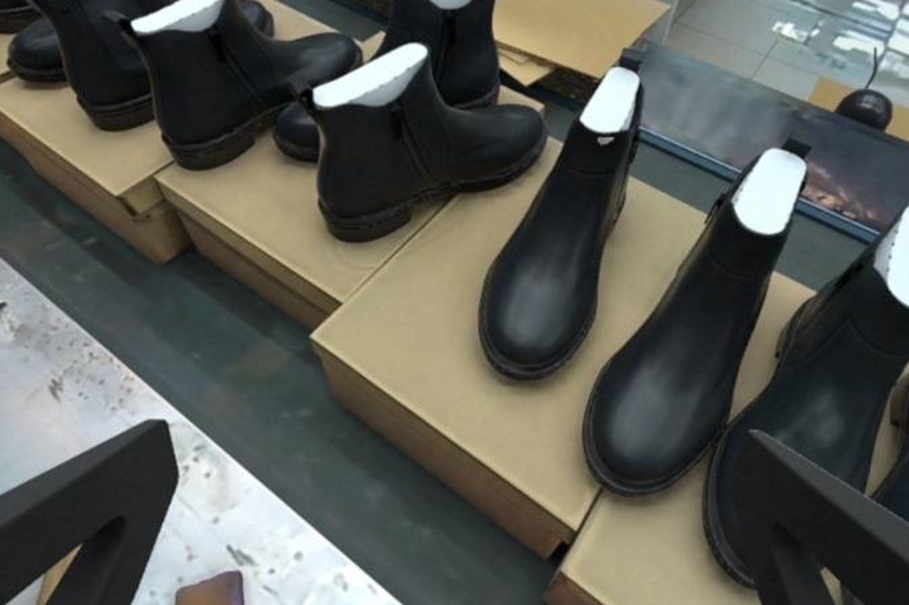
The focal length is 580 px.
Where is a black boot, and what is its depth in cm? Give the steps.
Position in the image: (534, 302)
Endpoints: (518, 381), (594, 85)
Size in the image = sqrt((594 - 518)**2 + (381 - 85)**2) = 306 px
Physical size ~ 25.1 cm
Depth = focal length * physical size / size in the image = 580 * 25.1 / 306 = 47.6 cm
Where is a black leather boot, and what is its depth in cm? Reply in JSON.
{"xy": [367, 174], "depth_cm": 49.5}
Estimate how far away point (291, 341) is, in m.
0.614
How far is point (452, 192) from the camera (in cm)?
57.7
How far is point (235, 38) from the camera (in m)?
0.546
